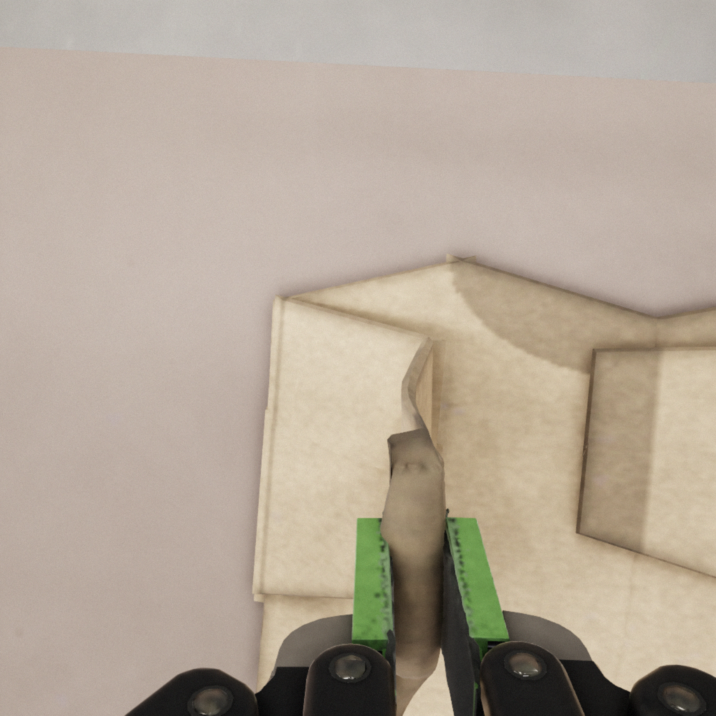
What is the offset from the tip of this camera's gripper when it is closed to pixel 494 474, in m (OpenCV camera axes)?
(0.041, 0.002, 0.125)

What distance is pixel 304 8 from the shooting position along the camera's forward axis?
3.791 feet

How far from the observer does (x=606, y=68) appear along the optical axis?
3.458ft

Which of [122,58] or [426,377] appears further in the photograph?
[122,58]

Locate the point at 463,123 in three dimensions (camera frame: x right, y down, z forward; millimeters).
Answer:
(40, -90, 267)

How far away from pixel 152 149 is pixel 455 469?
18.4cm

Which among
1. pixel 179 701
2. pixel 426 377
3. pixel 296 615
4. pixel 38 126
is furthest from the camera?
pixel 38 126

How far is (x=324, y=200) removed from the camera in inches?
11.06

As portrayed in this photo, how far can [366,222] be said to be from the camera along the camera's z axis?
27.7 centimetres

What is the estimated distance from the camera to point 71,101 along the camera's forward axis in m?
0.304

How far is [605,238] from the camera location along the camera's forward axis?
0.844 ft

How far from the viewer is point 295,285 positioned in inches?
11.24

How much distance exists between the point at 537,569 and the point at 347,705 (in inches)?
7.58

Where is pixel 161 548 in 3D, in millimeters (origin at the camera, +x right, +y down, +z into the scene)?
(-86, 84, 306)

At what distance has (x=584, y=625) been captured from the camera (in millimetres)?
261

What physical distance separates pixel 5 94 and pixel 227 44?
3.196ft

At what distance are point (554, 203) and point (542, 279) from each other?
0.029m

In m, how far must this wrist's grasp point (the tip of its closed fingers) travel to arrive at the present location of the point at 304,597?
0.160

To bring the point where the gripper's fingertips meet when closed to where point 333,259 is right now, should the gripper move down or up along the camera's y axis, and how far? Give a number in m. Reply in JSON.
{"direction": "up", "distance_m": 0.082}

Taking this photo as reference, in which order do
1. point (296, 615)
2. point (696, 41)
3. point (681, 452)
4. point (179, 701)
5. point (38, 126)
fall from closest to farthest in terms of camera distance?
point (179, 701) < point (681, 452) < point (296, 615) < point (38, 126) < point (696, 41)

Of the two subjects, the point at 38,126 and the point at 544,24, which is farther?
the point at 544,24

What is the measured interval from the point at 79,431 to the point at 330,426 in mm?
124

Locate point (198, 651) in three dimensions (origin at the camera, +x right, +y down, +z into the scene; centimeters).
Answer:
(-7.0, 12.8, 30.4)

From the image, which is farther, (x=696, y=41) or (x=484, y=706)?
(x=696, y=41)

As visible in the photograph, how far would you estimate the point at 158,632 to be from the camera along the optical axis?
1.011 feet

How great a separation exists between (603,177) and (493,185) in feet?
0.130

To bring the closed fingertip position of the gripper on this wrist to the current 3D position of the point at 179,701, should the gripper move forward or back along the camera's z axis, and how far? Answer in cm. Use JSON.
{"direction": "back", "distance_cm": 5.2}
